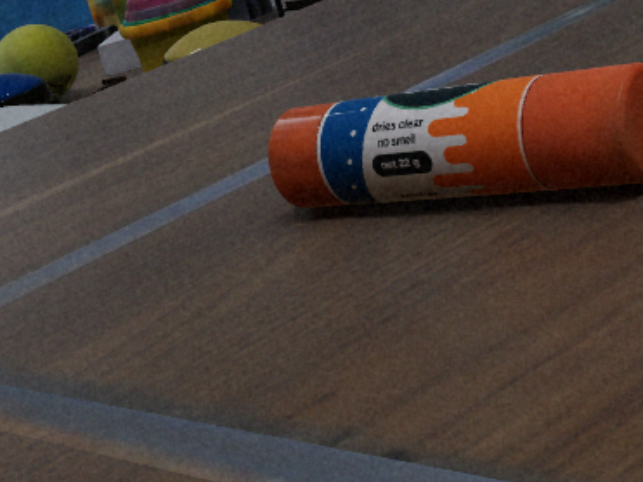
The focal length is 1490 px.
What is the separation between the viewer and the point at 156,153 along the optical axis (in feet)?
1.792

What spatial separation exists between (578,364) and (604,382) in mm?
10

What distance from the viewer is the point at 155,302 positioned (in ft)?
1.192

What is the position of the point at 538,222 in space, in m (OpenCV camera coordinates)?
(0.049, -0.004, 0.339)

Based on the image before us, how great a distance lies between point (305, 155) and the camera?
0.386 meters

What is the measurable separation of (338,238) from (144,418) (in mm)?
98

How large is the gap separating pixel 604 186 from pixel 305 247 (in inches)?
2.93

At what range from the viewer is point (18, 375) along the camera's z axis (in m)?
0.338

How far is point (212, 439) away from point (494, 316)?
6.1cm

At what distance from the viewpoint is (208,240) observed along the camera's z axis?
406mm

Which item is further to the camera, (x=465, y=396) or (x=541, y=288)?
(x=541, y=288)

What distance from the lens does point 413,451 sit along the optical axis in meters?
0.242

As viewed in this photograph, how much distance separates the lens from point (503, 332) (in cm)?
28.1

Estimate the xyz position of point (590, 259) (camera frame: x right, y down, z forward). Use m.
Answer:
(0.055, 0.004, 0.306)

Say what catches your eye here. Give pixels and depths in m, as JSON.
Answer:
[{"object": "orange glue stick", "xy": [382, 136], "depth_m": 0.371}]

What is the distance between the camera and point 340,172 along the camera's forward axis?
38.1 cm

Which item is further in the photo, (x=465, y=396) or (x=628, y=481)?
(x=465, y=396)

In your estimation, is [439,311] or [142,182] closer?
[439,311]
